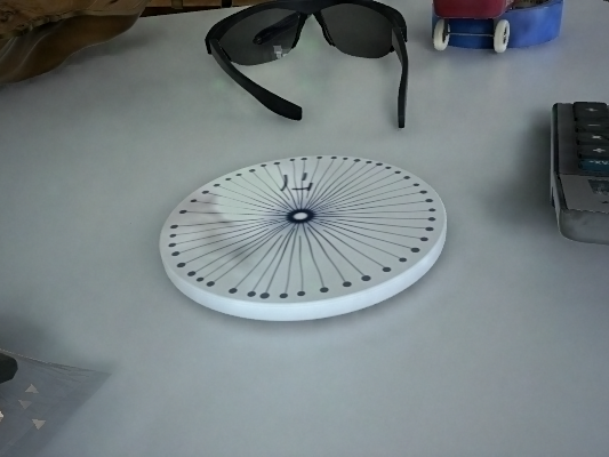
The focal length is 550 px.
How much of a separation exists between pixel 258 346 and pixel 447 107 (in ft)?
0.656

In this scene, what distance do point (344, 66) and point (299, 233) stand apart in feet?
0.770

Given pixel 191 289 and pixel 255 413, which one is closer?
pixel 255 413

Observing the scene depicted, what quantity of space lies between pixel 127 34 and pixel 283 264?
0.476 m

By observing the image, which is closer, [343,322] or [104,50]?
[343,322]

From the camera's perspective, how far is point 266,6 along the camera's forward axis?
39.6cm

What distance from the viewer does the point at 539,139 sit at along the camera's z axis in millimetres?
255

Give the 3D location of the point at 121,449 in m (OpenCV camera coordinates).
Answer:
(-0.043, 0.052, 0.130)

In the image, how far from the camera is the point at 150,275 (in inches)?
7.51

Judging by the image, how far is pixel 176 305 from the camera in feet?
0.575

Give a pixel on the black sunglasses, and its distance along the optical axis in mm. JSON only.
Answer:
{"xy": [361, 18], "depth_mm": 394}

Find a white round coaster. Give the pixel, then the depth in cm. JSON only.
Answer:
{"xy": [280, 230], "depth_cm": 19.3}

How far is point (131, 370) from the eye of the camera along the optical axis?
15.2cm

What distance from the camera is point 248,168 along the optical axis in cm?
23.9

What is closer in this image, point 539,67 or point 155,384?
point 155,384

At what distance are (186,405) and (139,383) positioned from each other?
17mm

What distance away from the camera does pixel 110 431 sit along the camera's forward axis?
5.33 inches

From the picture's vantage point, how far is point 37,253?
0.211 metres

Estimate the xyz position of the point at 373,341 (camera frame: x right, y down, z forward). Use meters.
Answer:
(0.019, 0.031, 0.153)
